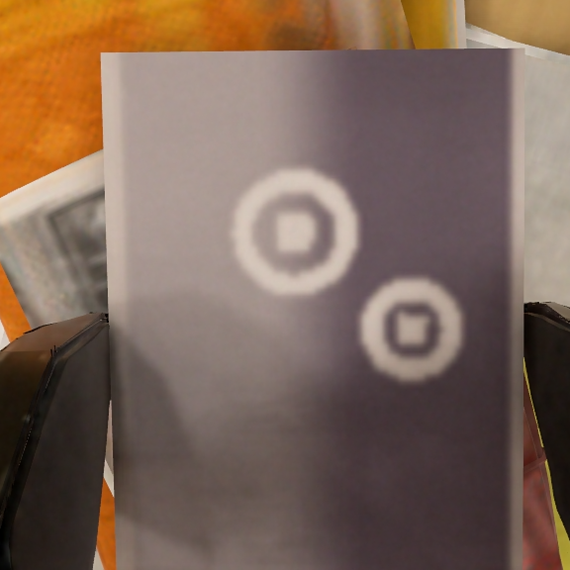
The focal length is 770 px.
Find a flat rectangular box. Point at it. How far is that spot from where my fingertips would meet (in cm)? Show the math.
Where the fingertips would meet: at (313, 318), depth ≈ 11.0 cm
Flat rectangular box: at (262, 392), depth ≈ 10.3 cm
Ahead = object depth - fingertip depth = 10.3 - 11.0 = -0.7 cm
Right of the fingertips ≈ -0.7 cm
Down from the fingertips ≈ 1.0 cm
Straight-line distance = √(ahead² + right² + down²) = √((-0.7)² + (-0.7)² + 1.0²) = 1.4 cm
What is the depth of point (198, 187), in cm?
10.1
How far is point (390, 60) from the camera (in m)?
0.100
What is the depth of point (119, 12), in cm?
13.4
